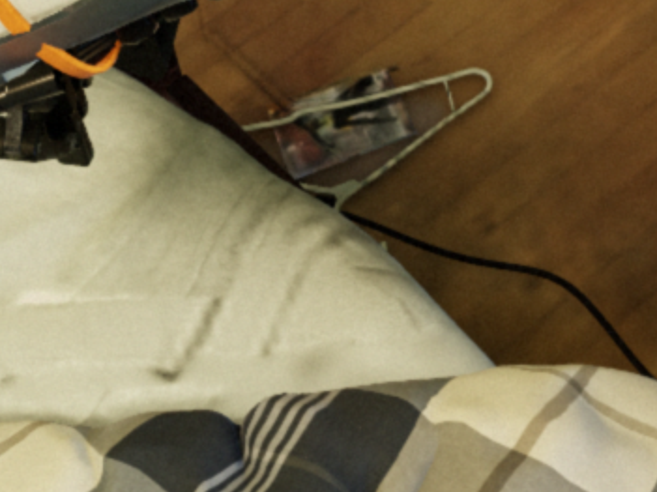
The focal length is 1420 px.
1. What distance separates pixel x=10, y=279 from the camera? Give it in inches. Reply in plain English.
It's about 39 inches away.
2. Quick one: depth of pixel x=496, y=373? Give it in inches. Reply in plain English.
Maybe 34 inches.
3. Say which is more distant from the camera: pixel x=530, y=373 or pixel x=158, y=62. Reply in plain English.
Pixel x=530, y=373 lies farther out.
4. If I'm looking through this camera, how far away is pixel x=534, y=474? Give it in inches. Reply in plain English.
The camera is 31 inches from pixel x=534, y=474.
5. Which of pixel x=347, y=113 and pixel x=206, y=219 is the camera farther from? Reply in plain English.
Pixel x=347, y=113 is further away.
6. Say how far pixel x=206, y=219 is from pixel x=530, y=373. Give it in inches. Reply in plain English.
Straight line: 10 inches.
